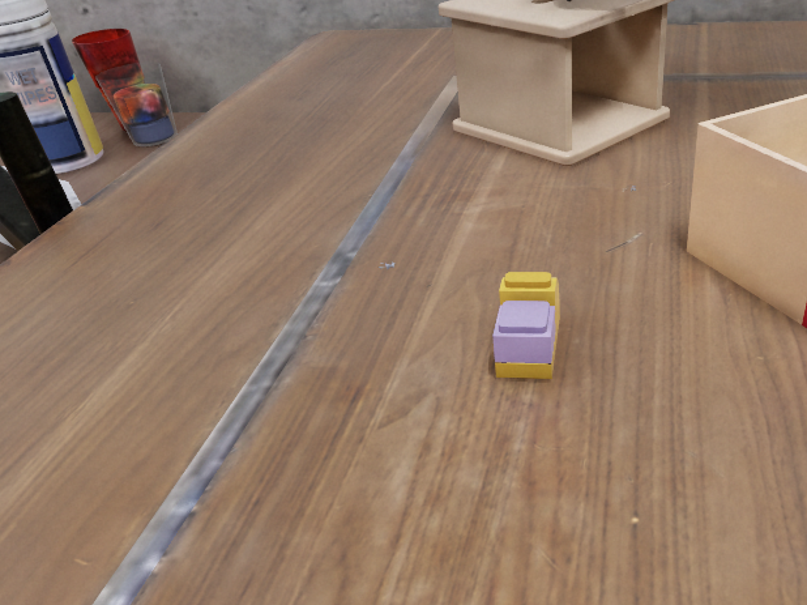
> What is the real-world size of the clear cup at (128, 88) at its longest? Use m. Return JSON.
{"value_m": 0.113}
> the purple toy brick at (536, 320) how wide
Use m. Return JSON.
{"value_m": 0.033}
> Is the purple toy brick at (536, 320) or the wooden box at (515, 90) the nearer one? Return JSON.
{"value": "purple toy brick"}
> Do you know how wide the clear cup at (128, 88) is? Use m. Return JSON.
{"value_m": 0.072}
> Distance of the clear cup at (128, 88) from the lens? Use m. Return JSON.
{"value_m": 1.072}
